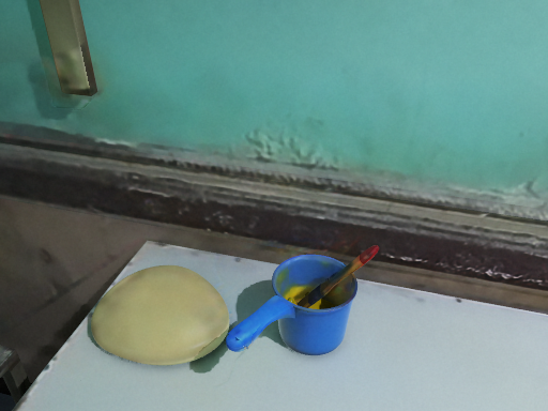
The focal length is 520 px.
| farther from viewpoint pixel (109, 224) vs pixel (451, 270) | Pixel (109, 224). |
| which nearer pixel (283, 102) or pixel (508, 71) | Pixel (508, 71). |
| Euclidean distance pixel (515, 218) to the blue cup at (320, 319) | 39.5 cm. |
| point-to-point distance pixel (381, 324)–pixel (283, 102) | 44.8 cm. |
